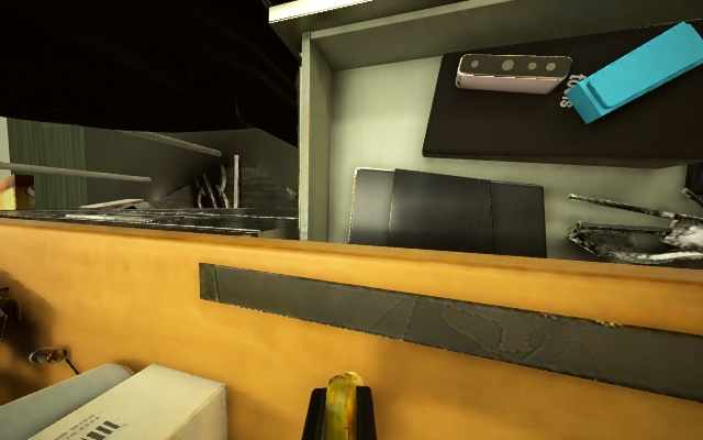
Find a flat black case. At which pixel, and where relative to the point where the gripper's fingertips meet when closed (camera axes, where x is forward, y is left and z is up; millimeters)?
[559,161], offset (120, -201, 133)

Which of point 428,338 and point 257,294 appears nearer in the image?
point 428,338

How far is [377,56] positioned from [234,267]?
26.4 centimetres

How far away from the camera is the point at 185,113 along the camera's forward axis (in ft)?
1.960

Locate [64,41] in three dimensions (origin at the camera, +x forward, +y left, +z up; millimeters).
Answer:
(393, 505, 314)

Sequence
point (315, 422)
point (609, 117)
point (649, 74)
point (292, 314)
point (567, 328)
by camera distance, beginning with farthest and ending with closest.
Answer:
point (609, 117), point (649, 74), point (292, 314), point (567, 328), point (315, 422)

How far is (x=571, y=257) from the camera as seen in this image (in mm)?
229

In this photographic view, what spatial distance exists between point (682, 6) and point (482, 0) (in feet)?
0.529

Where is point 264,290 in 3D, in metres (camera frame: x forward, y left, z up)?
(0.141, 0.055, -0.045)

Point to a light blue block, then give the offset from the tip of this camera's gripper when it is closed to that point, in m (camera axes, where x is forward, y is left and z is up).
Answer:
(635, 80), offset (0.070, -0.209, 0.178)

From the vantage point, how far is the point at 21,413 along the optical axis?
13.3 cm

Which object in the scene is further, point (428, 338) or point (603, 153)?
point (603, 153)

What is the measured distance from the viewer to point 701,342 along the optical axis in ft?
0.286

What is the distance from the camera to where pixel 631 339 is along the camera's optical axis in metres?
0.093

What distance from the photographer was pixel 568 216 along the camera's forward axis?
0.228 metres

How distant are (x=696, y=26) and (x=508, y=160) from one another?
141 millimetres

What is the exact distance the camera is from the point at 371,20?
21.2 centimetres

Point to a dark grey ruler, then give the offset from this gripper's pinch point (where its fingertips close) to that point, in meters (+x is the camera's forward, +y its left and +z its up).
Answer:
(437, 323), offset (0.022, -0.048, 0.024)

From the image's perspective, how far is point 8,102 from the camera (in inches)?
13.36

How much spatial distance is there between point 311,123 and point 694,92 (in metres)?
0.309
